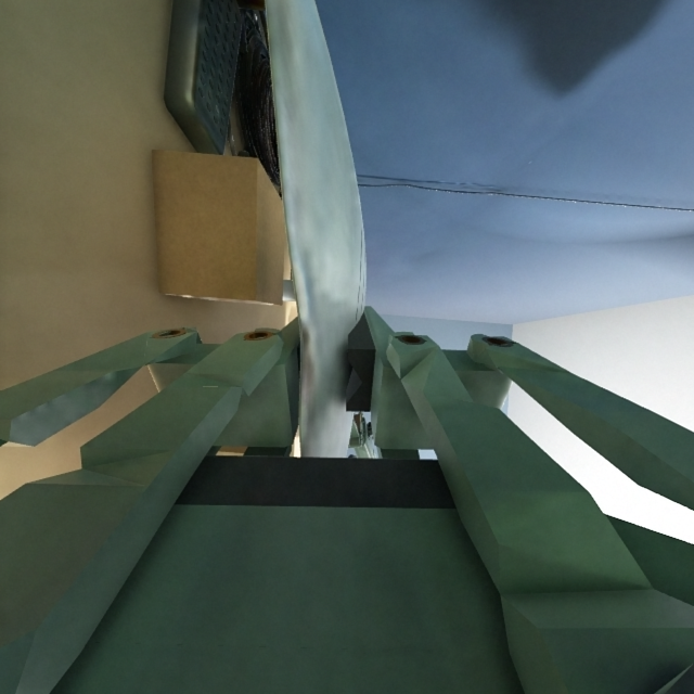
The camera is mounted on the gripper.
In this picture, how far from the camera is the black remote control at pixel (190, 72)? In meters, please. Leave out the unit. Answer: 0.147
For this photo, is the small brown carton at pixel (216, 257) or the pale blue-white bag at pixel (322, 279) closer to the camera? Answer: pale blue-white bag
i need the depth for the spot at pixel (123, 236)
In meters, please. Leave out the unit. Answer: 0.130
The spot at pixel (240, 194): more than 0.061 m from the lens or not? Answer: yes
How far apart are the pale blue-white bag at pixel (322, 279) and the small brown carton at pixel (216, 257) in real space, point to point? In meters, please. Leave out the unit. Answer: 0.156
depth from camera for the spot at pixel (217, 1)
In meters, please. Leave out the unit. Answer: 0.165
